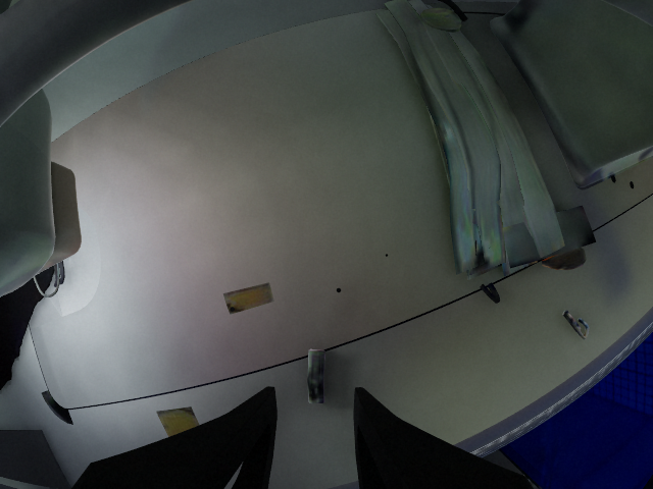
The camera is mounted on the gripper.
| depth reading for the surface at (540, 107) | 15.2 centimetres |
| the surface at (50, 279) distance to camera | 14.1 centimetres |
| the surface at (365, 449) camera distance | 8.5 centimetres |
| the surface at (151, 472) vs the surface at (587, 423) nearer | the surface at (151, 472) |
